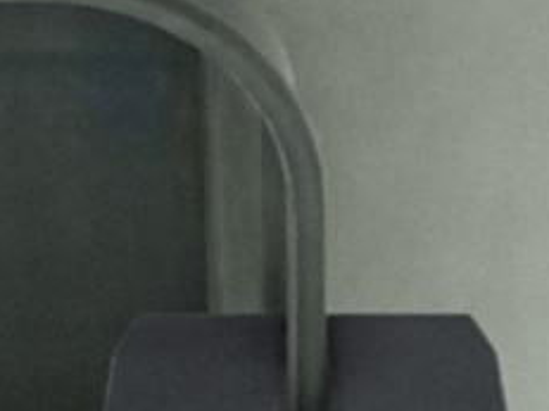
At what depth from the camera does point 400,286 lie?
7.52 inches

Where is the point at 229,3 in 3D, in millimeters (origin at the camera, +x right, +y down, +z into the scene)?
(-4, -19, 127)

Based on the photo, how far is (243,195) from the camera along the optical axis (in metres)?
0.156

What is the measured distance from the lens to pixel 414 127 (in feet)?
0.590

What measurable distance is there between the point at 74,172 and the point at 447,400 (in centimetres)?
6.7

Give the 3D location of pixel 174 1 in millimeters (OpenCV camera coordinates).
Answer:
(-8, -17, 113)

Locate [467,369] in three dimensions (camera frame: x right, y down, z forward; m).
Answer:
(0.018, 0.016, 0.130)

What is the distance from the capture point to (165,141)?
0.171m

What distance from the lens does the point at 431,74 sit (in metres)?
0.176

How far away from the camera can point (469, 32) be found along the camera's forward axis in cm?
17.3

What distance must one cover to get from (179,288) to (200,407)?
2.16 inches

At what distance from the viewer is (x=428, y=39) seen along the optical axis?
0.570 feet

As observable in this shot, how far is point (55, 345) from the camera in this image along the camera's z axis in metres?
0.187

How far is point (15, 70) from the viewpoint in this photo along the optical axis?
16.8cm
